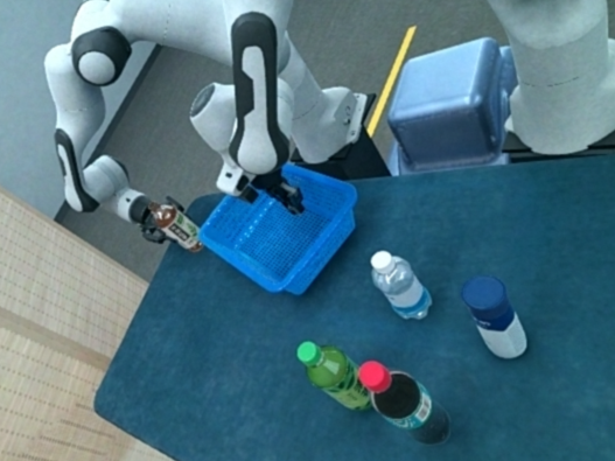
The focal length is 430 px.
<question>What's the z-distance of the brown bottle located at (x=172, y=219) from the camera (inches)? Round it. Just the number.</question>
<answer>41</answer>
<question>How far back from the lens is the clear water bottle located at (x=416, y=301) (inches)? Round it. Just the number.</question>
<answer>29</answer>
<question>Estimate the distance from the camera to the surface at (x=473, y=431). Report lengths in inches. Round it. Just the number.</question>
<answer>26</answer>
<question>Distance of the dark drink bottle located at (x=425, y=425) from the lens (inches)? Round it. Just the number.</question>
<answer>23</answer>
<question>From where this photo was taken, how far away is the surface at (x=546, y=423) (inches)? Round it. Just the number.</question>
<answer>25</answer>
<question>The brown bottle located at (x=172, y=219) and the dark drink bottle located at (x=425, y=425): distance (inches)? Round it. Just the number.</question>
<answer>29</answer>
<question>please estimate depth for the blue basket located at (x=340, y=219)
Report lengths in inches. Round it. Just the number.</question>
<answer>34</answer>
